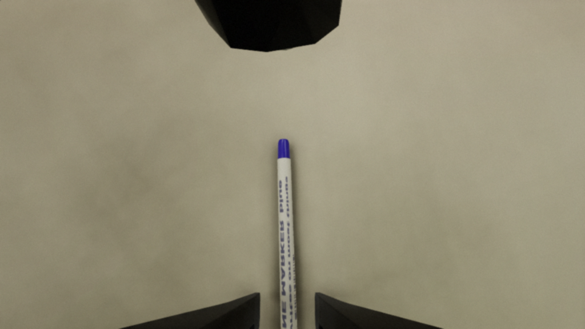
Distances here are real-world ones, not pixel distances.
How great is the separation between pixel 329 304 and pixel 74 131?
0.609ft

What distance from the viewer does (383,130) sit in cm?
13.7

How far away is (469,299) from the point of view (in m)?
0.111

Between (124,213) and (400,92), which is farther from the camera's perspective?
(400,92)

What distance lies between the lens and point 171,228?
0.121m

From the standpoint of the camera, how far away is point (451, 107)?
0.466 ft

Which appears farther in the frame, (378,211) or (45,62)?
(45,62)

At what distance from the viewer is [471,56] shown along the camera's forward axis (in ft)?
0.503

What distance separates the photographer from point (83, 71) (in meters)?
0.150

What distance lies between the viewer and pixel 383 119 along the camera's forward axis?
14.0 cm

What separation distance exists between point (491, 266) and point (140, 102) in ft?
0.793

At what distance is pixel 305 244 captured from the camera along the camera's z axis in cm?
11.9

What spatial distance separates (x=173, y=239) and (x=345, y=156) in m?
0.115

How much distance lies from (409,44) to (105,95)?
0.741 ft

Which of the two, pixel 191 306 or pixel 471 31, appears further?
pixel 471 31

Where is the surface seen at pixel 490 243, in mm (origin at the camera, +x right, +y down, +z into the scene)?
(115, 46, 119)

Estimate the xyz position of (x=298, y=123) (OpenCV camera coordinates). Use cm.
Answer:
(0.4, -2.8, 13.9)
